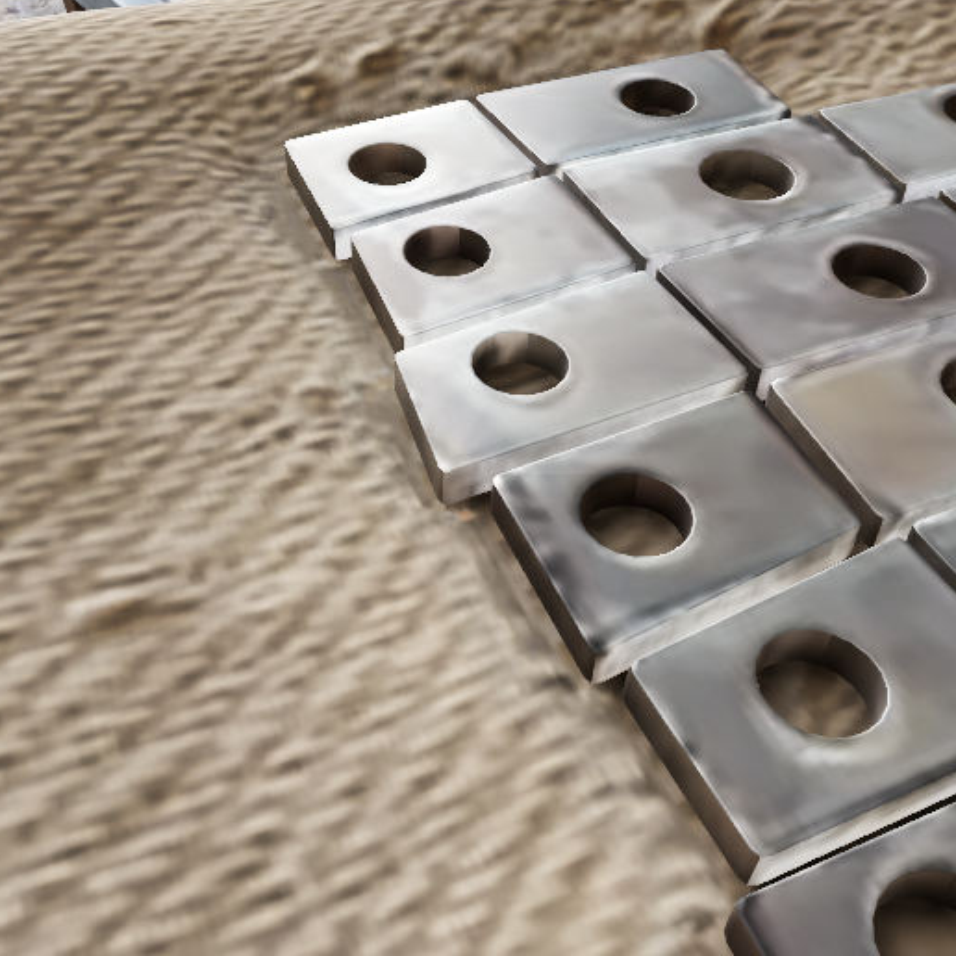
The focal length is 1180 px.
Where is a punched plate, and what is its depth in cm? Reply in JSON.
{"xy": [923, 690], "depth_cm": 10.6}
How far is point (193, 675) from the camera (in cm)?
11.3
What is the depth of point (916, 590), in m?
0.115
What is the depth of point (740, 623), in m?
0.112
